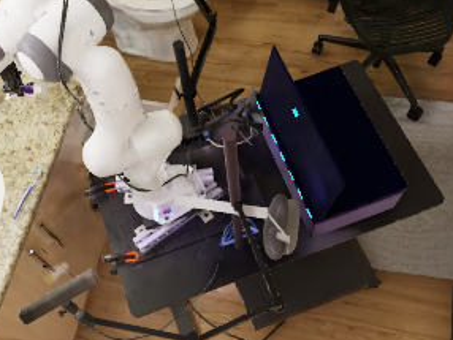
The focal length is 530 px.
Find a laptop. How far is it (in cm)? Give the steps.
Location: (352, 162)
Edge pixels: (277, 147), (362, 107)
Size in pixels = √((362 - 277)² + (147 - 107)²) = 94 px
True size ≈ 29.2 cm
Distance from the camera = focal length · true size / size in pixels = 530 · 29.2 / 94 = 164.6 cm
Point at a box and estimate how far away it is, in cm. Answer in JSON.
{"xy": [376, 206], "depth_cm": 153.8}
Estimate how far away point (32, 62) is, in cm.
101.0
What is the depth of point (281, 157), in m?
1.612
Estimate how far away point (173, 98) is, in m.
1.906
